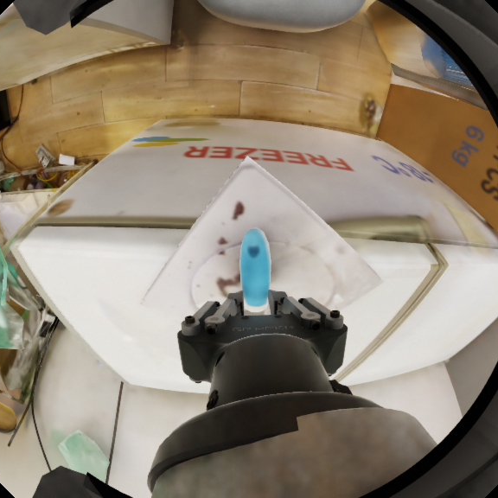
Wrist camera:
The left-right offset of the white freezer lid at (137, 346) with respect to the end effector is 0.20 metres to the left.
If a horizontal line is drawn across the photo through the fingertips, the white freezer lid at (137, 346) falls below it.
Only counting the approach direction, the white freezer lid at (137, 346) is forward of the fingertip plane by 0.11 metres.
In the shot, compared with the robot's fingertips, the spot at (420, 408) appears lower.
